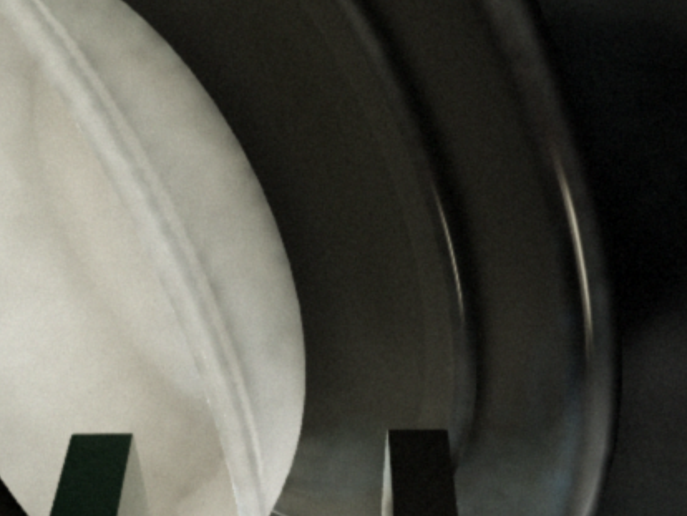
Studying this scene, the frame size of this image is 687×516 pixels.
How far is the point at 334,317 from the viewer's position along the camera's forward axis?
149mm

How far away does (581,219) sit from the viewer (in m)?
0.105

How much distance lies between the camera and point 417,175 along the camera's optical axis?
0.119 m

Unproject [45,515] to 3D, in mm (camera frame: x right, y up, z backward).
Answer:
(-63, -54, -203)

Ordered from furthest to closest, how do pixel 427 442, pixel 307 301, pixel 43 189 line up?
pixel 43 189
pixel 307 301
pixel 427 442

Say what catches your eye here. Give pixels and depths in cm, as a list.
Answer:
- white bowl [29,180]: 20.3 cm

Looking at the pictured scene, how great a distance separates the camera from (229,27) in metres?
0.137

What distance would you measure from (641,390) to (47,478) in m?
0.135

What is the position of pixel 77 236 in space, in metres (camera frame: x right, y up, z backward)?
(-0.055, 0.004, -0.203)

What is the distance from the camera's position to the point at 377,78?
0.384ft

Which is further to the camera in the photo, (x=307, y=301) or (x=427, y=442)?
(x=307, y=301)

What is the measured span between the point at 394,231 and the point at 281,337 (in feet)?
0.069

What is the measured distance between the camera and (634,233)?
0.106m

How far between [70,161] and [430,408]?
0.092 meters

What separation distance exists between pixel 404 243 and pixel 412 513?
0.134ft

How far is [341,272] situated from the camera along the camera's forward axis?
5.60 inches

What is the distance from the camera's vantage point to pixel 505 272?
116 mm
